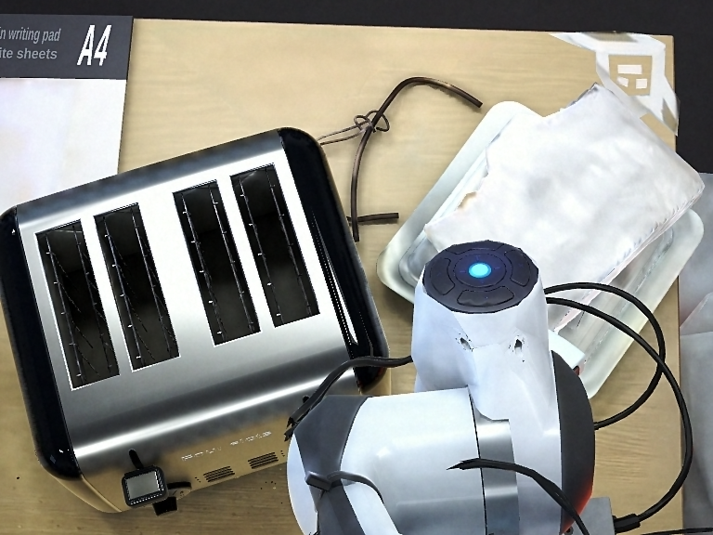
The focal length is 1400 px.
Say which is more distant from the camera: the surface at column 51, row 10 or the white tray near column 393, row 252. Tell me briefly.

Farther: the surface at column 51, row 10

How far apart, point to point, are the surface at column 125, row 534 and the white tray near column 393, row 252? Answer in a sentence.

I get 35 cm.

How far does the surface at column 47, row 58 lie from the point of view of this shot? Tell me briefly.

Depth: 139 cm.

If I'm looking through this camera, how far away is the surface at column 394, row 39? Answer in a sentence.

Its depth is about 139 cm.

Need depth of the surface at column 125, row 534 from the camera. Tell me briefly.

Approximately 124 cm.

